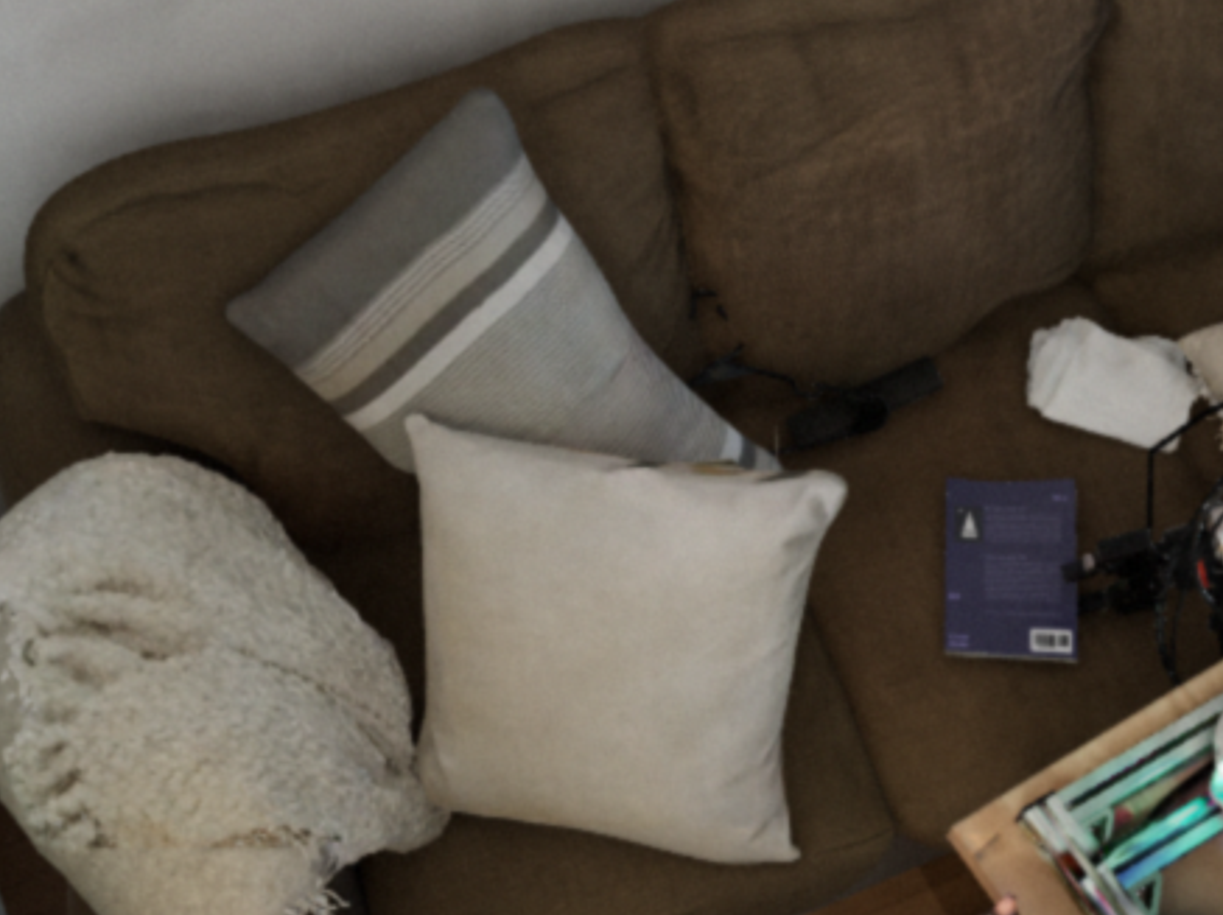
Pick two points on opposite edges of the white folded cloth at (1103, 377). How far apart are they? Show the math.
Actual span ≈ 20.8 cm
Endpoints: (1030, 355), (1191, 404)
Span in the image = sqrt((1191 - 1030)^2 + (404 - 355)^2) = 168 px
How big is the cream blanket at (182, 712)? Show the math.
Actual span ≈ 48.9 cm
Endpoints: (5, 515), (332, 878)
Span in the image = sqrt((332 - 5)^2 + (878 - 515)^2) = 489 px
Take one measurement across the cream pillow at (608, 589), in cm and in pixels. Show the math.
Actual span ≈ 39.6 cm
Endpoints: (576, 828), (627, 459)
Span in the image = sqrt((627 - 576)^2 + (828 - 459)^2) = 373 px
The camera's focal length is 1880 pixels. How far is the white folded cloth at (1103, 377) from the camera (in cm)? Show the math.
Distance = focal length * actual span / span in the image = 1880 * 20.8 / 168 = 232.8 cm
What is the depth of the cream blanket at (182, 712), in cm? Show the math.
Distance = focal length * actual span / span in the image = 1880 * 48.9 / 489 = 188.0 cm
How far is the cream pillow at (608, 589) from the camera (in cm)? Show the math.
Distance = focal length * actual span / span in the image = 1880 * 39.6 / 373 = 199.6 cm
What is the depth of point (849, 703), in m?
2.197
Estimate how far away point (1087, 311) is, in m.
2.448
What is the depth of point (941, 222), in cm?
218.7
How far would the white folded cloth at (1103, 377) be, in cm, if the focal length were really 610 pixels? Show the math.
Distance = focal length * actual span / span in the image = 610 * 20.8 / 168 = 75.5 cm
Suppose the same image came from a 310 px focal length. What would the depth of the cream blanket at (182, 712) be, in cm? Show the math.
Distance = focal length * actual span / span in the image = 310 * 48.9 / 489 = 31.0 cm
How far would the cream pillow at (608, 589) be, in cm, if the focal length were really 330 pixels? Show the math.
Distance = focal length * actual span / span in the image = 330 * 39.6 / 373 = 35.0 cm
